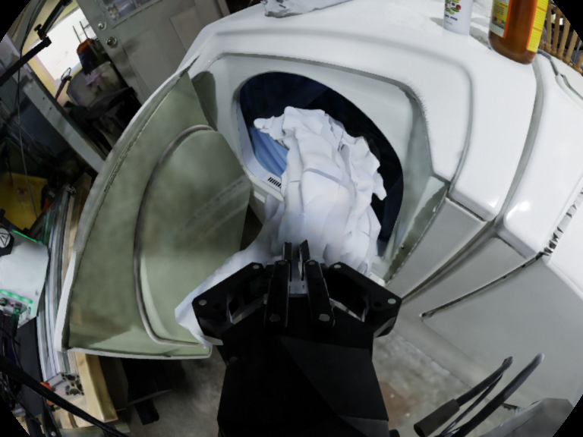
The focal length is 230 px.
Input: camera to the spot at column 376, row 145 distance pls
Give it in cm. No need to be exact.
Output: 97 centimeters
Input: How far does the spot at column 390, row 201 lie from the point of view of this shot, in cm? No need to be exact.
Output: 69 centimeters
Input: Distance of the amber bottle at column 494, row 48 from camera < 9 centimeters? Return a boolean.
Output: false
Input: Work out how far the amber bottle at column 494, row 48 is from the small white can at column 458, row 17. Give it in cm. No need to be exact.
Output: 7 centimeters
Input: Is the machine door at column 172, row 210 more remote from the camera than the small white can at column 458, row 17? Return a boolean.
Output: true
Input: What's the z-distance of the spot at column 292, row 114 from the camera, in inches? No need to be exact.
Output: 14 inches
